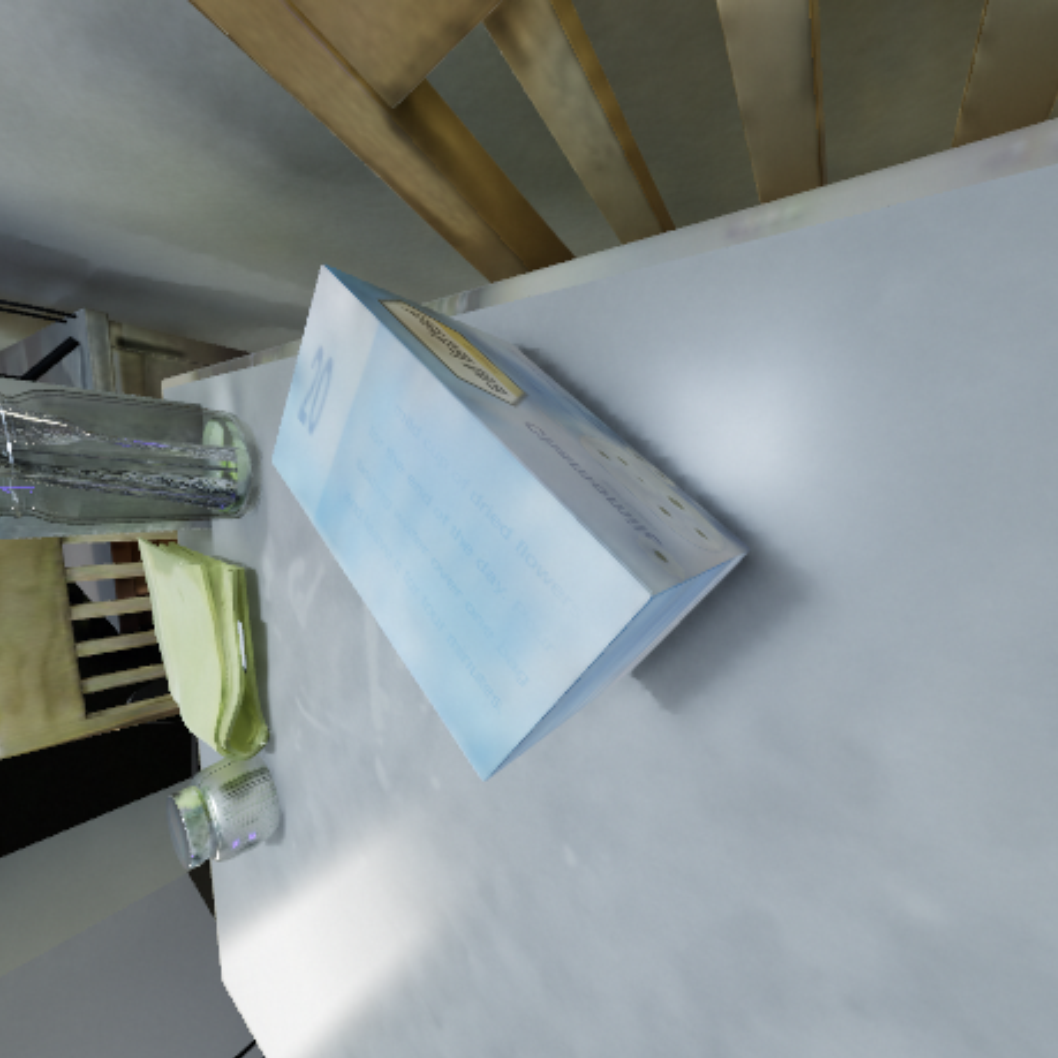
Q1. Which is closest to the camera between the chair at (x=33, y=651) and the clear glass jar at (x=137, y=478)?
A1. the clear glass jar

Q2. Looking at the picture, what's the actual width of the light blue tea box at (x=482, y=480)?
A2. 13.2 cm

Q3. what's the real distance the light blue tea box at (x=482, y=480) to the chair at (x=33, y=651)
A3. 99.9 cm

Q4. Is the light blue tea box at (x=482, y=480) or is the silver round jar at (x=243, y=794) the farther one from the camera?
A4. the silver round jar

